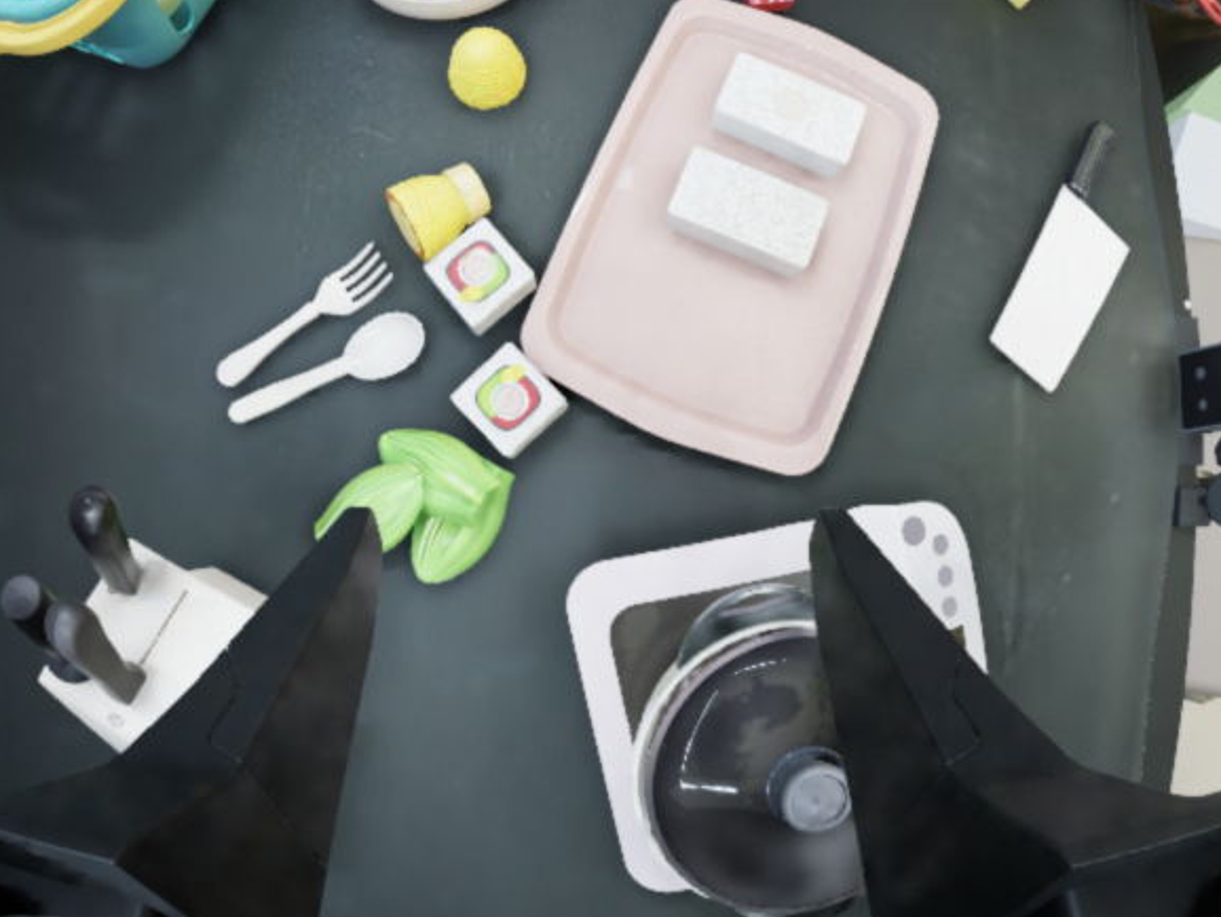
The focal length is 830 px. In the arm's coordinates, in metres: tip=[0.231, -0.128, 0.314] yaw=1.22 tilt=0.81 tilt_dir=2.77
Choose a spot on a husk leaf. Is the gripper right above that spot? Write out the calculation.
Husk leaf: at (436, 560)
Spot straight below the gripper: (589, 510)
Offset right in the image ≈ -0.068 m
Offset up in the image ≈ -0.023 m
Image right, in the arm's axes = (cos(yaw), sin(yaw)) = (cos(1.22), sin(1.22)) = (0.344, 0.939)
Image up, in the arm's axes = (-sin(yaw), cos(yaw)) = (-0.939, 0.344)
Move = offset right × image right + offset up × image up = -0.068 × (0.344, 0.939) + (-0.023) × (-0.939, 0.344) = (-0.002, -0.072) m
Target = tip + move = (0.231, -0.128) + (-0.002, -0.072) = (0.229, -0.200) m
Length of the move = √((-0.002)² + (-0.072)²) = 0.072 m
Lined up (within 0.02 m)? 0.072 ≥ 0.02, so no
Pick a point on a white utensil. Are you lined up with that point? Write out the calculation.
White utensil: at (406, 339)
Spot straight below the gripper: (589, 510)
Offset right in the image ≈ -0.085 m
Offset up in the image ≈ 0.079 m
Image right, in the arm's axes = (cos(yaw), sin(yaw)) = (cos(1.22), sin(1.22)) = (0.344, 0.939)
Image up, in the arm's axes = (-sin(yaw), cos(yaw)) = (-0.939, 0.344)
Move = offset right × image right + offset up × image up = -0.085 × (0.344, 0.939) + 0.079 × (-0.939, 0.344) = (-0.103, -0.053) m
Target = tip + move = (0.231, -0.128) + (-0.103, -0.053) = (0.128, -0.181) m
Length of the move = √((-0.103)² + (-0.053)²) = 0.116 m
Lined up (within 0.02 m)? 0.116 ≥ 0.02, so no
